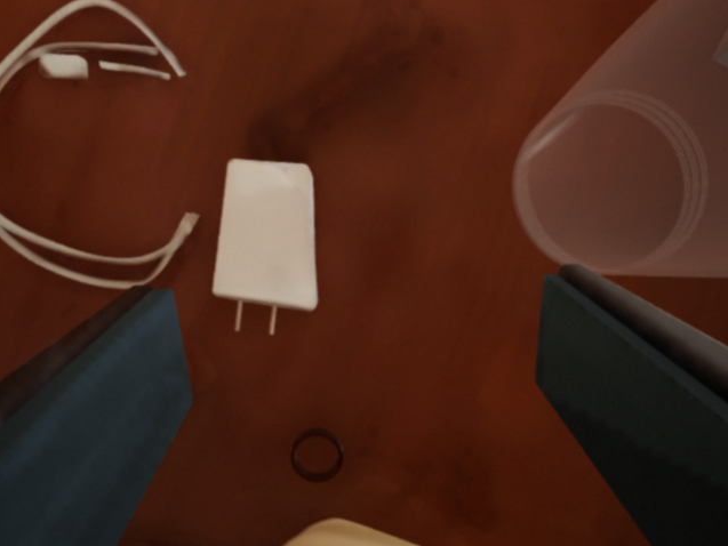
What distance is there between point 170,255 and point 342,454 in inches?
4.24

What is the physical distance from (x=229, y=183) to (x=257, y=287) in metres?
0.039

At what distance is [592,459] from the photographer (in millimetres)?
63

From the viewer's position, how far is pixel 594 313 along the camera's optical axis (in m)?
0.061

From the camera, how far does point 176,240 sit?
0.614ft

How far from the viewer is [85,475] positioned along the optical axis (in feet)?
0.160

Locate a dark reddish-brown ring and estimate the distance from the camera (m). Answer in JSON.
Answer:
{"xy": [310, 433], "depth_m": 0.187}

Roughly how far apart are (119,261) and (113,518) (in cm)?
15.1

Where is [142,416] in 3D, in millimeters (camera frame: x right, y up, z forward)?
(-30, -19, 62)

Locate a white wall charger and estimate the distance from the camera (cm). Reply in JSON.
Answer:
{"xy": [278, 198], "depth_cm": 17.1}

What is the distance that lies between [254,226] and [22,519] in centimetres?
13.7

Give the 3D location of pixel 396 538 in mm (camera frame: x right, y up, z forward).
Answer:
(13, -109, 191)

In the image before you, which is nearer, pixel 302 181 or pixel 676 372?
pixel 676 372

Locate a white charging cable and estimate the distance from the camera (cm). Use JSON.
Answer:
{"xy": [94, 1], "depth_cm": 19.2}

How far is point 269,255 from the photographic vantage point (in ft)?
0.563

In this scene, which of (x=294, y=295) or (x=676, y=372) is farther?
(x=294, y=295)

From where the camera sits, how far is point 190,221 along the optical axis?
0.188 meters

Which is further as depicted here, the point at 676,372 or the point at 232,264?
the point at 232,264

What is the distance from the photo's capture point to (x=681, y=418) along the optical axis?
0.045 m

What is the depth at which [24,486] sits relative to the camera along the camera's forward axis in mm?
40
